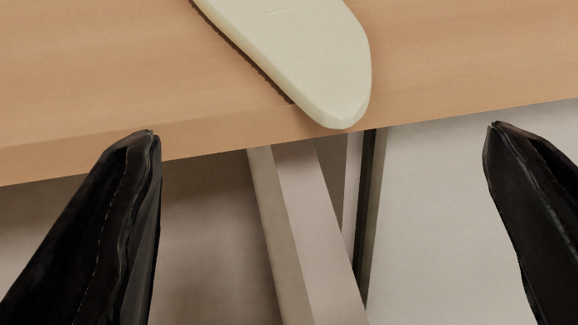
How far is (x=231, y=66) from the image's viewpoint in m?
0.211

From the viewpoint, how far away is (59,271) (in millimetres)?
93

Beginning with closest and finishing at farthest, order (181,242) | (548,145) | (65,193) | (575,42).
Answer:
(548,145)
(575,42)
(181,242)
(65,193)

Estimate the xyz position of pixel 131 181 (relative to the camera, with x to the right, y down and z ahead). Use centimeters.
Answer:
(-2.6, 0.3, 10.5)

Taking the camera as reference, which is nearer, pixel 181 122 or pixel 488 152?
pixel 488 152

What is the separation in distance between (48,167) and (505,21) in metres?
0.158

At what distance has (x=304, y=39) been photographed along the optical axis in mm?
202

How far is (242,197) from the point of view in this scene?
1.428 feet

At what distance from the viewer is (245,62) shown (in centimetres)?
21.2

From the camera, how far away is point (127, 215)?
0.100 metres

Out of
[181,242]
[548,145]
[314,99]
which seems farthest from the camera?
[181,242]

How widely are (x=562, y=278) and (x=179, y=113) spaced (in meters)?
0.129

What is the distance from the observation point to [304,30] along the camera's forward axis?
0.205 m

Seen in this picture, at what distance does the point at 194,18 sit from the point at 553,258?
164 millimetres

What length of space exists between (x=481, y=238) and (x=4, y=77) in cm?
22.0

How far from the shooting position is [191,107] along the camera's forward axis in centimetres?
19.8

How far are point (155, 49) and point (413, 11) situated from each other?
0.298 ft

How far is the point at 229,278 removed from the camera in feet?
1.287

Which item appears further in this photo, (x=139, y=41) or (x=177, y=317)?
(x=177, y=317)

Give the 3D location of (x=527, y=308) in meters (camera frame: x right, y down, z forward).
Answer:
(0.137, 0.084, 0.377)

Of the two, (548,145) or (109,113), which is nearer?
(548,145)

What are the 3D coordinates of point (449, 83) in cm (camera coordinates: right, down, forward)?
(5.0, -2.5, 20.5)
